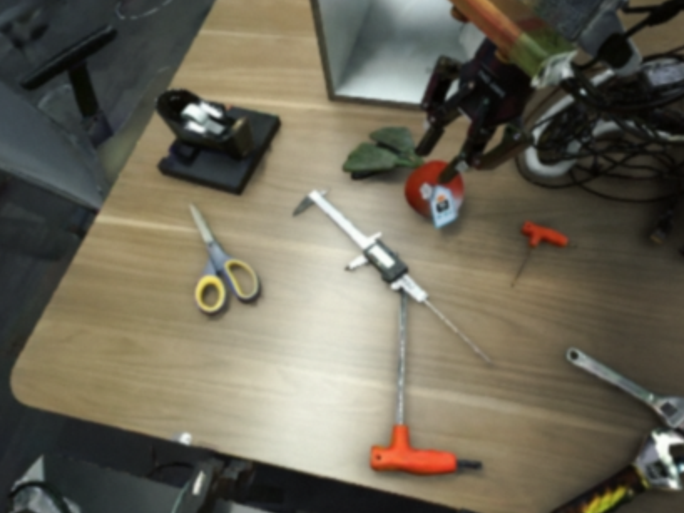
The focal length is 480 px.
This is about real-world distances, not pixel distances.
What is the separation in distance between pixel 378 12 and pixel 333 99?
219mm

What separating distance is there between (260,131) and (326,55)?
0.508 ft

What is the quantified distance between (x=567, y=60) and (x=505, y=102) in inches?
4.15

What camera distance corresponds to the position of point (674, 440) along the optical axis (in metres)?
0.498

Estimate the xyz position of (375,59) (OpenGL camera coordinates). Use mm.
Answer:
(57, 339, -829)

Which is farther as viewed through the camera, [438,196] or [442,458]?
[438,196]

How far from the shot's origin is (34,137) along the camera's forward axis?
919 mm

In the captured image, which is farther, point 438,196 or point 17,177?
point 17,177

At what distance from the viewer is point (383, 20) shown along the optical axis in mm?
876

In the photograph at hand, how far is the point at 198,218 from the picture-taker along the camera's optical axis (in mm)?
715

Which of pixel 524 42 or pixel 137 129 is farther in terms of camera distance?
pixel 137 129

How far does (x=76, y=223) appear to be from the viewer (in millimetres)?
1046

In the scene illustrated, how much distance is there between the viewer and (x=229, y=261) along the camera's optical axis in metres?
0.666

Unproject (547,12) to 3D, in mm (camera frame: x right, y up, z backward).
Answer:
(173, 205, -405)

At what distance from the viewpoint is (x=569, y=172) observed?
2.236 ft

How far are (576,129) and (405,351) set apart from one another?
1.365ft

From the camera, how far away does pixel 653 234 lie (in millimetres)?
608
